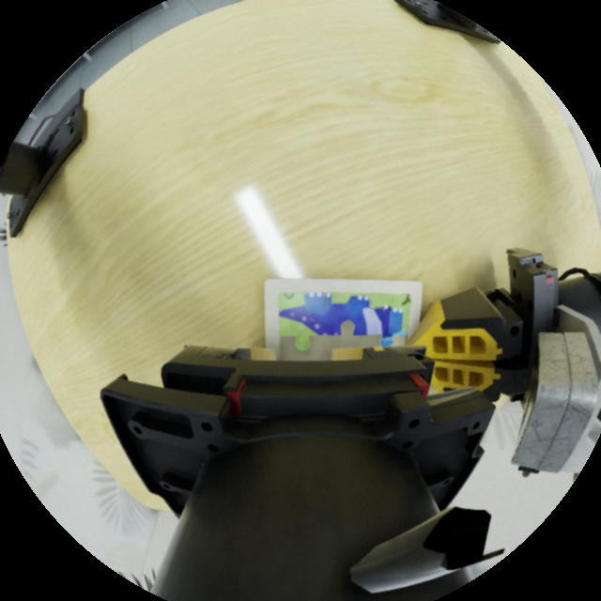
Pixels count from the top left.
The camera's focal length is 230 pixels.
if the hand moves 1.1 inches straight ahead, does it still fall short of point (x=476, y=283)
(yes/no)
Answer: No
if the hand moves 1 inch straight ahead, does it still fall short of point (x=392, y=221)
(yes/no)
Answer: No
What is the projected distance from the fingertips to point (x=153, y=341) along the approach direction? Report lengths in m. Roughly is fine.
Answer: Still 0.01 meters.
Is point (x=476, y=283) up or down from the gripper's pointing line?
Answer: Move the gripper up.
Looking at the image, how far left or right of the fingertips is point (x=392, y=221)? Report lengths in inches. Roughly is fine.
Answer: Close to 2 inches right.
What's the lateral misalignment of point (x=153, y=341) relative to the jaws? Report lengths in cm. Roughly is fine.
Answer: My estimate is 12 centimeters left.
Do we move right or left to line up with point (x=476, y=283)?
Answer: I'm going with right.
